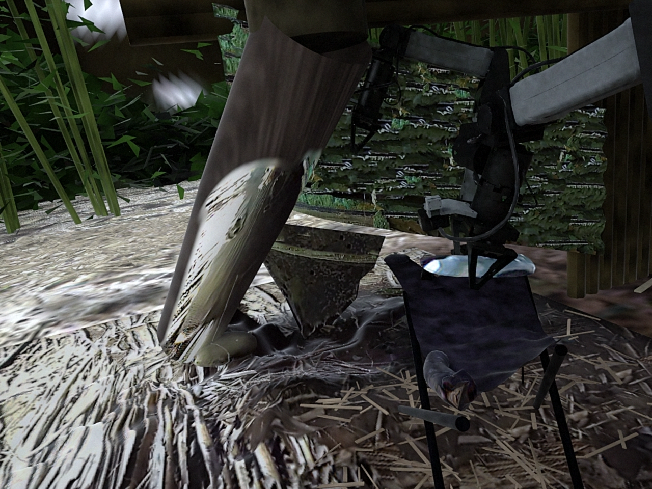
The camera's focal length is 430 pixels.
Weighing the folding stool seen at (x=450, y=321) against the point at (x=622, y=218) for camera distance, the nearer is the folding stool seen at (x=450, y=321).
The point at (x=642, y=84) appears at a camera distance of 145 cm.
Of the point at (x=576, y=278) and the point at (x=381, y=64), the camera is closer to the point at (x=381, y=64).
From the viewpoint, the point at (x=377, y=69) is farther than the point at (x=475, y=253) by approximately 34 cm.
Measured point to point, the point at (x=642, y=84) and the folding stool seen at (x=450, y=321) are 126 cm apart.
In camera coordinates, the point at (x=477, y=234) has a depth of 62 cm.
